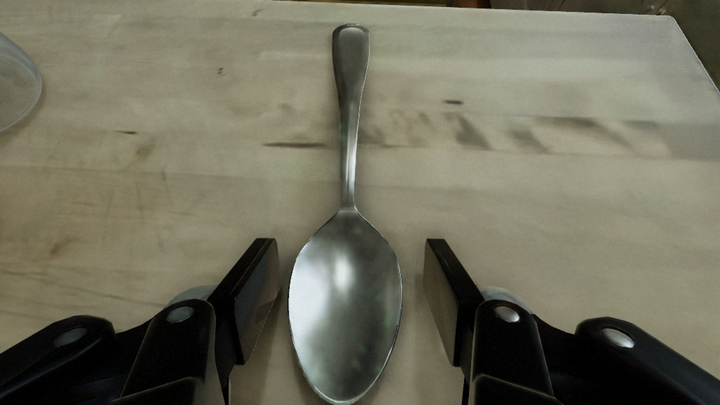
<question>Tell which is farther away: the spot at pixel (313, 261) or the spot at pixel (363, 351).</question>
<answer>Farther: the spot at pixel (313, 261)</answer>
<question>the spot at pixel (187, 297) vs the silver spoon at pixel (328, 318), which is further away</question>
<answer>The silver spoon at pixel (328, 318) is the farther one.</answer>
<question>The spot at pixel (353, 385) further away than the spot at pixel (331, 272)?</question>
<answer>No</answer>
<question>How far is the spot at pixel (187, 297) from the silver spoon at pixel (328, 318)? (Unit: mm)</question>
<answer>Best guess: 45 millimeters.</answer>
<question>Give me the depth of the spot at pixel (238, 262). (Unit: mm)</question>
<answer>It's roughly 84 millimeters from the lens.</answer>
<question>Checking: how far is the spot at pixel (343, 145) from my camera right now? (Unit: mm)</question>
<answer>The camera is 129 millimeters from the spot at pixel (343, 145).</answer>
<question>Can you measure the spot at pixel (331, 272) to the spot at pixel (353, 385)? (Unit: mm)</question>
<answer>Looks like 41 millimeters.</answer>
